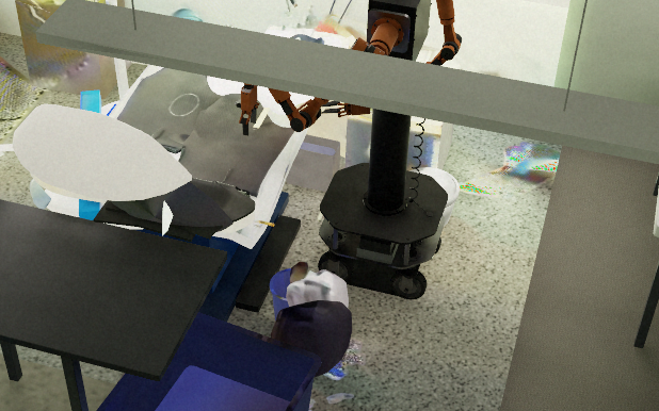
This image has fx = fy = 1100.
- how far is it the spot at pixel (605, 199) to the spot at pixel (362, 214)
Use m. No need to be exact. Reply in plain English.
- The distance separating the spot at pixel (605, 199) and the spot at pixel (362, 214) is roughly 1.4m.
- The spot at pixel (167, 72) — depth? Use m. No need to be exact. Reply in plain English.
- The spot at pixel (167, 72) sits 4.8m from the camera.
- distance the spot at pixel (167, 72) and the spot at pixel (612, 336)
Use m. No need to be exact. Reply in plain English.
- The direct distance between the spot at pixel (167, 72) and the spot at pixel (612, 336) works out to 2.2m.
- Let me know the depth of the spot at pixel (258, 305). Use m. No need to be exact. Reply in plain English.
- The range from the camera to the spot at pixel (258, 305) is 4.7m.
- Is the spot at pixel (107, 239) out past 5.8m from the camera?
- no
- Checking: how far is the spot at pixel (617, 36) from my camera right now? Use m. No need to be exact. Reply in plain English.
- The scene depth at the spot at pixel (617, 36) is 5.2m.
